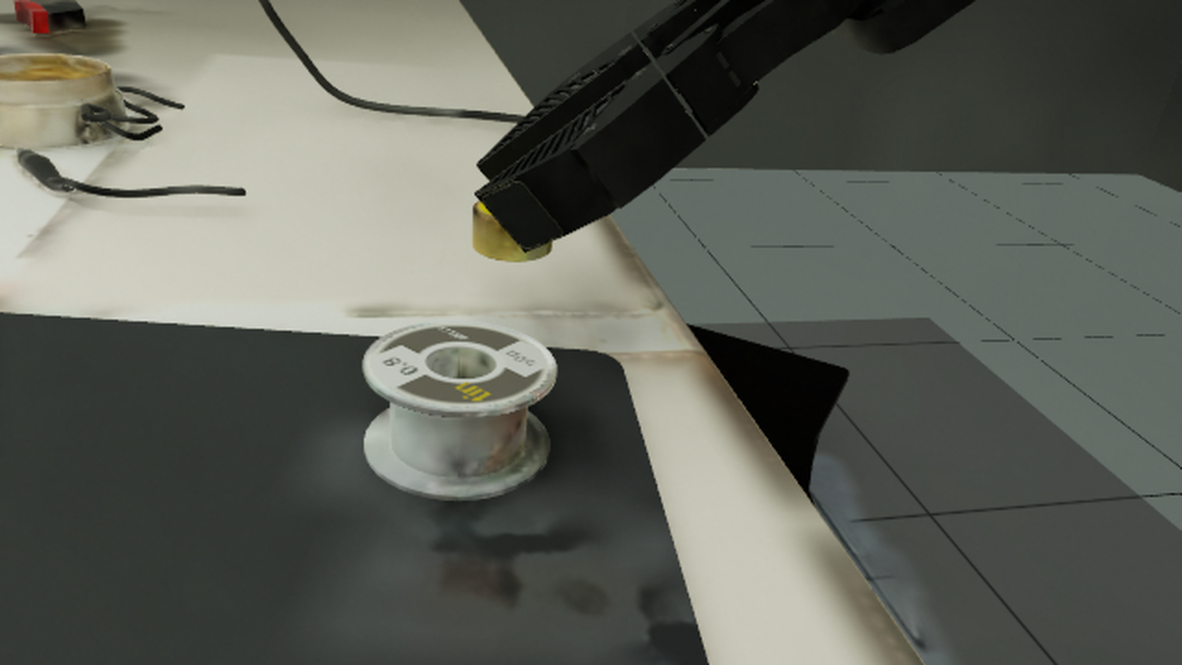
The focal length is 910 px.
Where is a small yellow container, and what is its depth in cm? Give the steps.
Position in the image: (518, 253)
Edges: (473, 244), (547, 254)
Apparent span = √((547 - 473)² + (254 - 244)²) = 75 px
Physical span ≈ 2.7 cm
Distance = focal length × physical span / apparent span = 910 × 2.7 / 75 = 32.8 cm
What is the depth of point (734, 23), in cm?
28.1
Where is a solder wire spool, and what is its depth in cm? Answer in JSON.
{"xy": [484, 429], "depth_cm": 26.0}
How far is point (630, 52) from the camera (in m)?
0.326
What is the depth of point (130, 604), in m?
0.215
